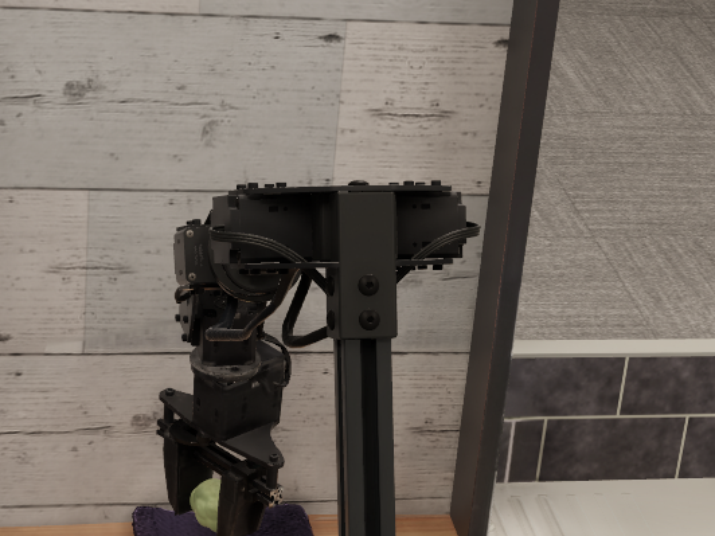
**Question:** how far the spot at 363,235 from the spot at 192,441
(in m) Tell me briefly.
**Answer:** Straight line: 0.381m.

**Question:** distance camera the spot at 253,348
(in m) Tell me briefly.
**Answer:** Depth: 1.188m.

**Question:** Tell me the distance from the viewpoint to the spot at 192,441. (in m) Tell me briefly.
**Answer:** Estimated at 1.219m.

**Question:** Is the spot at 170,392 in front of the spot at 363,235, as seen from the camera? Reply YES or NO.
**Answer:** NO

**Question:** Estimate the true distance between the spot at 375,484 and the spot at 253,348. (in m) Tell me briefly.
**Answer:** Somewhere around 0.320m.

